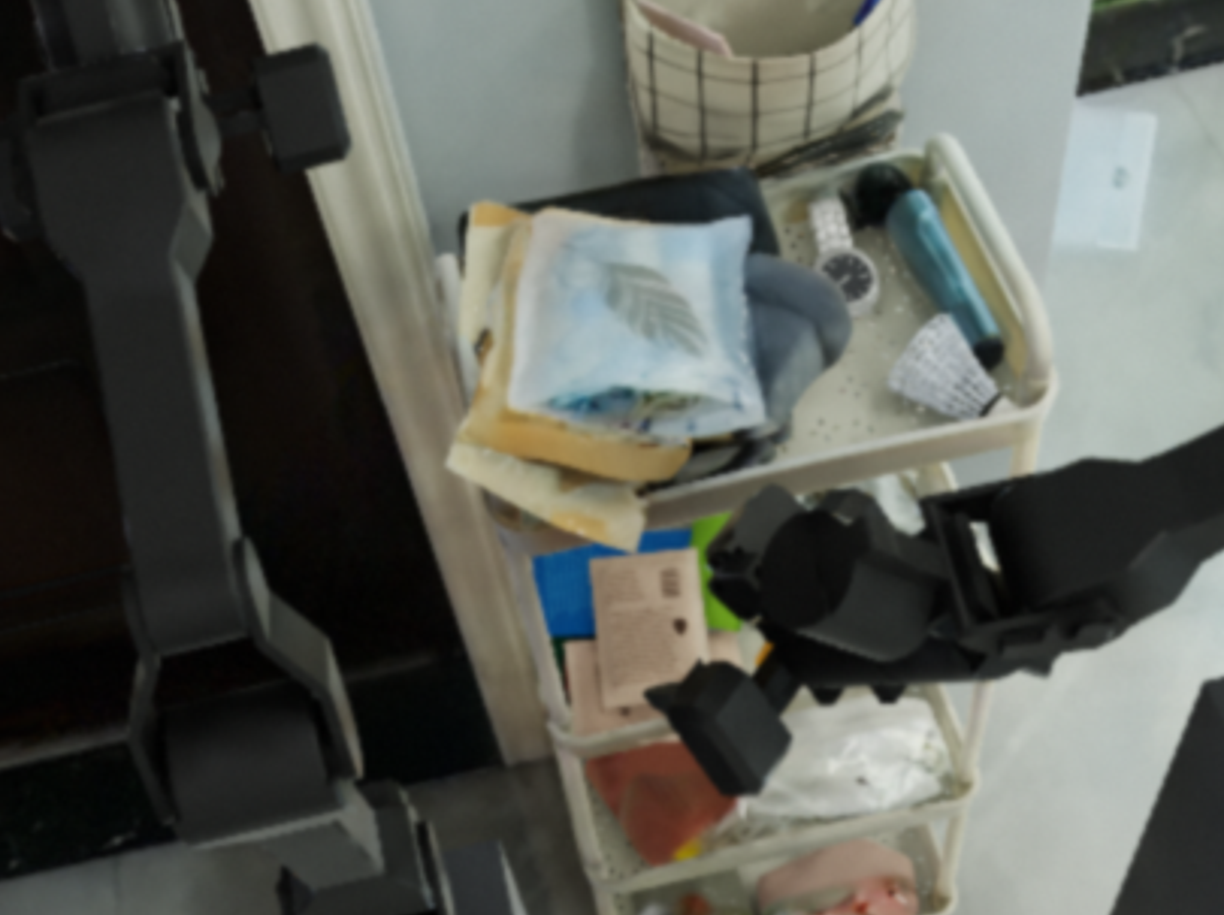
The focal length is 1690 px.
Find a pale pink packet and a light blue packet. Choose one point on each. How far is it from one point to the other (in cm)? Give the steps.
Pale pink packet: at (651, 632), depth ~ 130.8 cm
Light blue packet: at (645, 357), depth ~ 100.7 cm
Gap in the image plane ~ 22.1 cm
Depth gap = 130.8 - 100.7 = 30.1 cm
Straight-line distance = sqrt(gap in the image plane**2 + depth gap**2) = sqrt(22.1**2 + 30.1**2) = 37.3 cm
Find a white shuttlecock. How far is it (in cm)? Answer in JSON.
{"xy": [962, 363], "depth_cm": 108.2}
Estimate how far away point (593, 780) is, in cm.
157.8
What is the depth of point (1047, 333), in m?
1.010
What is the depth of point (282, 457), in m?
1.678
